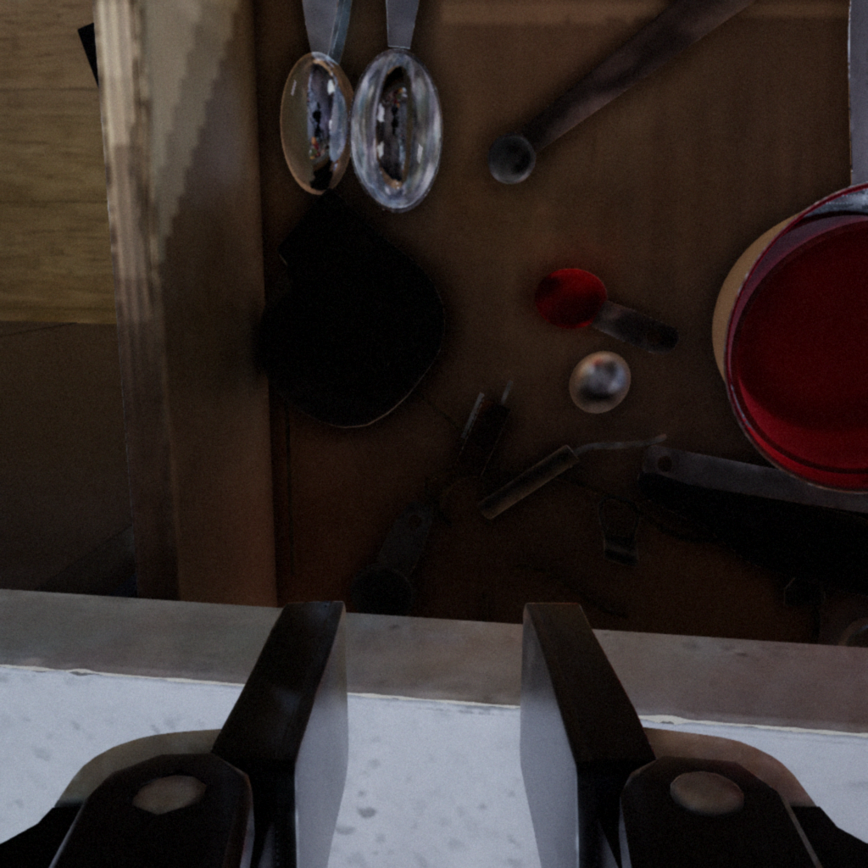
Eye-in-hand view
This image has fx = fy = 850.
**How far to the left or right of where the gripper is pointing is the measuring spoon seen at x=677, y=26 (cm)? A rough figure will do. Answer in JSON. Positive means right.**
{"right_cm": 8}

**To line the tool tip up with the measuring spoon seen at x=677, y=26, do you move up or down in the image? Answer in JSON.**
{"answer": "up"}

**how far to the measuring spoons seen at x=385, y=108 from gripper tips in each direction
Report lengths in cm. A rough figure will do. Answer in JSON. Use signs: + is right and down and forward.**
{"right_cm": -2, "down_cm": -11, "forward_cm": 20}

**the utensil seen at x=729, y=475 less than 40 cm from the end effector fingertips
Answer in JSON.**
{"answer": true}

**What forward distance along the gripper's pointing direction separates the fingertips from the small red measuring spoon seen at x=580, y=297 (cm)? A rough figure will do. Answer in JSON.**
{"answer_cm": 20}

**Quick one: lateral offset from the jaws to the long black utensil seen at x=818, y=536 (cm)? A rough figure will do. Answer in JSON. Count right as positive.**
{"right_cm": 13}

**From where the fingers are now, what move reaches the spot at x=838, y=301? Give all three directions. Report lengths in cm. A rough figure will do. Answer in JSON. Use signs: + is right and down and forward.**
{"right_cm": 13, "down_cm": -4, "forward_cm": 18}

